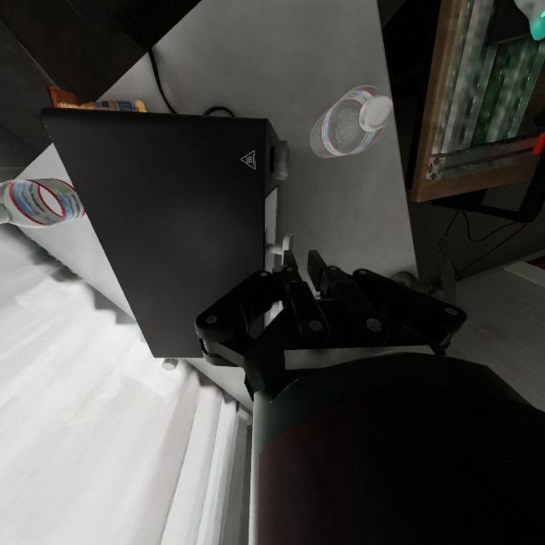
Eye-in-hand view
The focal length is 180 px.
> Depth of the black oven at pixel 169,213 from the viewer (cm)?
~20.5 centimeters
> Depth of the spot at pixel 391,306 from the viewer (cm)?
~11.3 centimeters
> Depth of the power cord at pixel 151,54 from the viewer (cm)?
~27.5 centimeters
